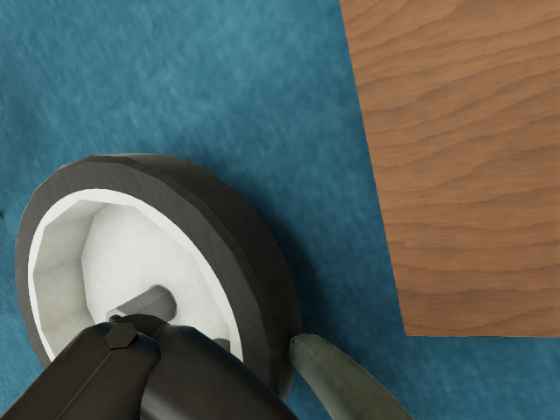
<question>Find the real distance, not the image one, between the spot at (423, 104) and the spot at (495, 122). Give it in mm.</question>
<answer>15</answer>
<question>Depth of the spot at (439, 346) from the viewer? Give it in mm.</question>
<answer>140</answer>
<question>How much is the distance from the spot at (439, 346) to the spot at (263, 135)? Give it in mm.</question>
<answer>120</answer>
